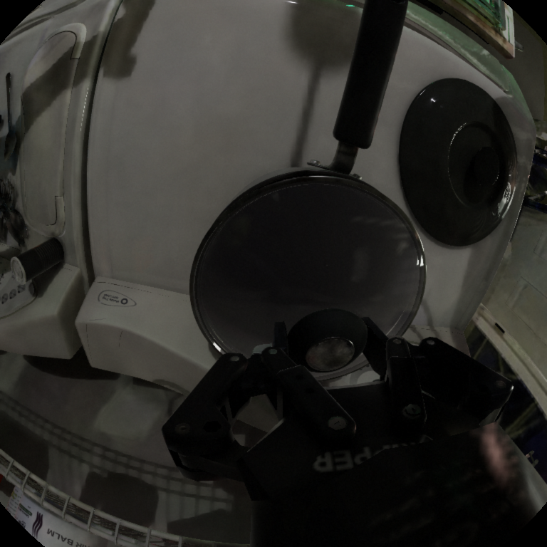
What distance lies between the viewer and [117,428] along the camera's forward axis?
407mm

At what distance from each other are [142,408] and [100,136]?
0.572m

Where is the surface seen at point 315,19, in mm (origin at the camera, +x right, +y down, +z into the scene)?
(47, -287, 168)

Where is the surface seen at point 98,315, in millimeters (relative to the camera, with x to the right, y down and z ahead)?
(-240, 57, 275)

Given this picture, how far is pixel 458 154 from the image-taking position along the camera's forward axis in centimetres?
22.2

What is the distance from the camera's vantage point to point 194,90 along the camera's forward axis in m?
0.211

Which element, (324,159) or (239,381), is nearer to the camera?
(239,381)

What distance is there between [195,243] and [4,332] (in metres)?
0.363

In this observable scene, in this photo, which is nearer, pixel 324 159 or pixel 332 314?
pixel 332 314

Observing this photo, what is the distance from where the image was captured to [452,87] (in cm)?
18.6

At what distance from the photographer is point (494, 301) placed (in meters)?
1.114

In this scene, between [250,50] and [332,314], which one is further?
[250,50]

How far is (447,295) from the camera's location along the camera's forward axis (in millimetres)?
339

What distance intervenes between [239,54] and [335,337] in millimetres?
292

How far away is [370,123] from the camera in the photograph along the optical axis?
13.2cm

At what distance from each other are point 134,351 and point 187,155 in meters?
0.266

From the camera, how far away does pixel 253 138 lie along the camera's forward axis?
0.790 feet
